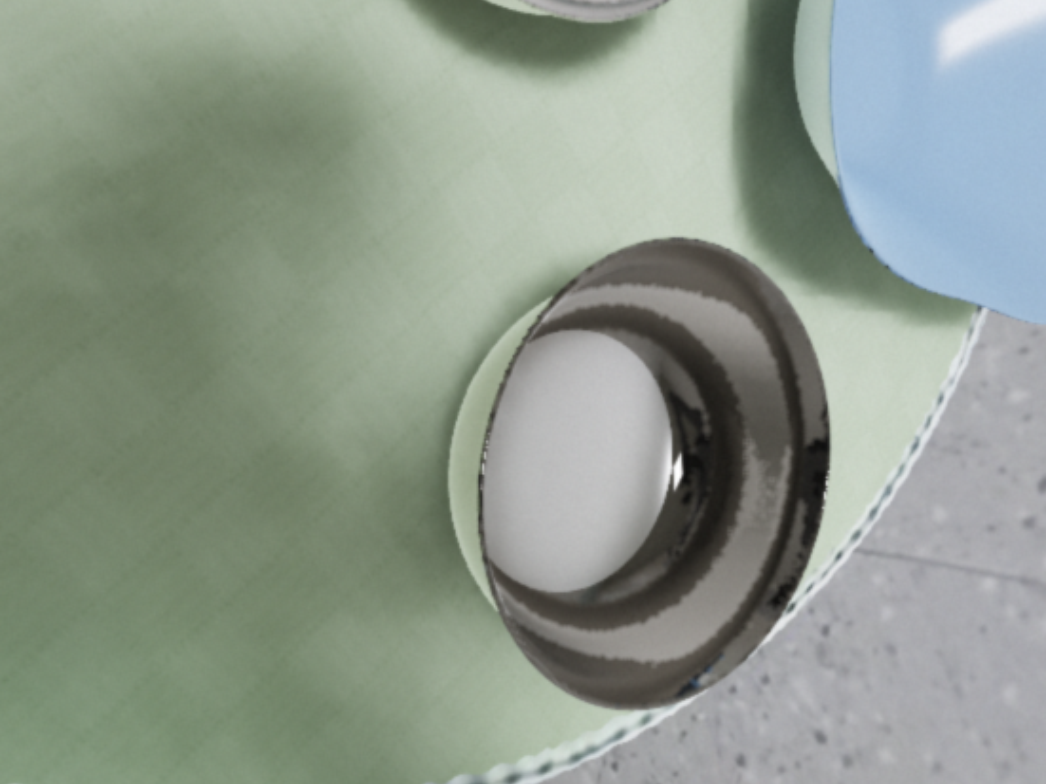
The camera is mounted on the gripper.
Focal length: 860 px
the steel bowl at pixel (674, 467) breadth (mm) = 123
the steel bowl at pixel (674, 467) vs the blue square bowl at pixel (969, 14) nearer = steel bowl
measured distance the steel bowl at pixel (674, 467) to the blue square bowl at pixel (969, 14) (mm) = 224
